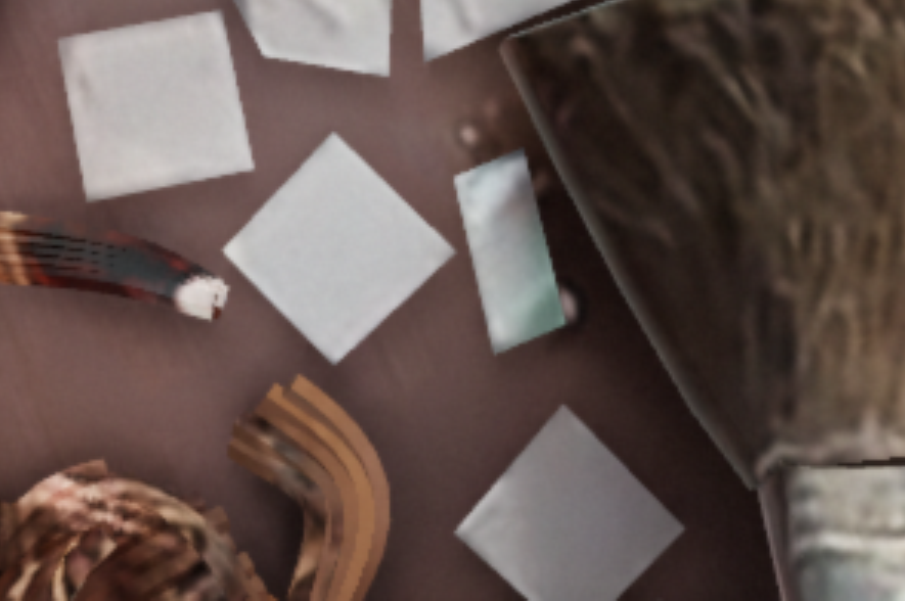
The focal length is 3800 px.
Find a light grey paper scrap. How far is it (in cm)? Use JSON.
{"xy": [569, 553], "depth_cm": 43.5}
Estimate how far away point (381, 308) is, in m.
0.437
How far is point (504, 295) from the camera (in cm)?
43.9
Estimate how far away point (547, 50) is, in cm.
43.1
